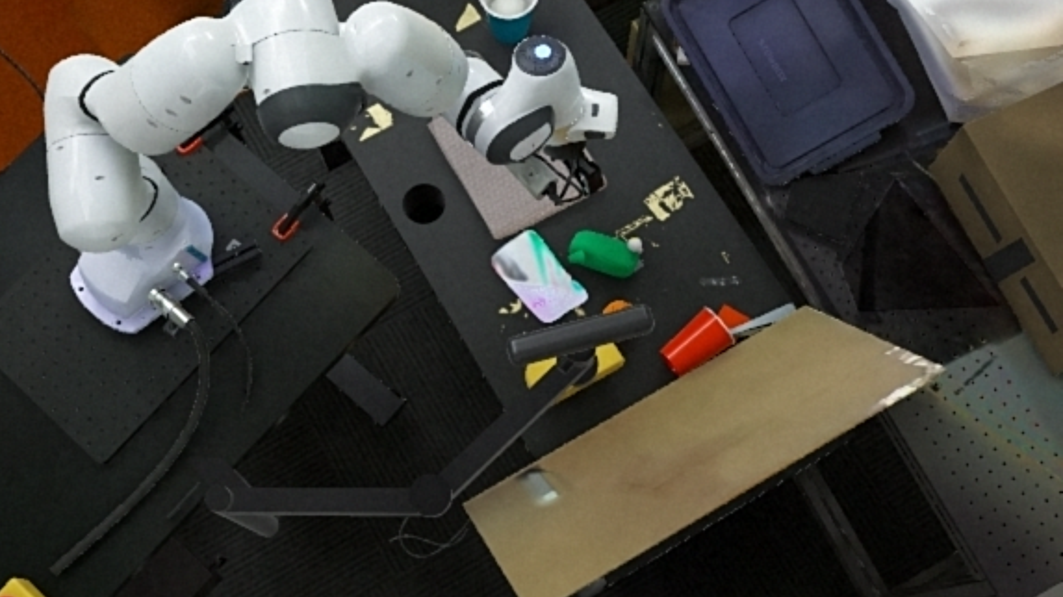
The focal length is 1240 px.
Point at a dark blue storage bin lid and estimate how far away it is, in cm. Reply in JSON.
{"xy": [772, 34], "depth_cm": 202.5}
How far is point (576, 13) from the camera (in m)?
2.199
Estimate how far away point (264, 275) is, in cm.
188.5
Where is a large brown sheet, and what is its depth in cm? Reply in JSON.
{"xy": [579, 508], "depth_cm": 175.1}
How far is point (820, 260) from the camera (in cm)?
196.9
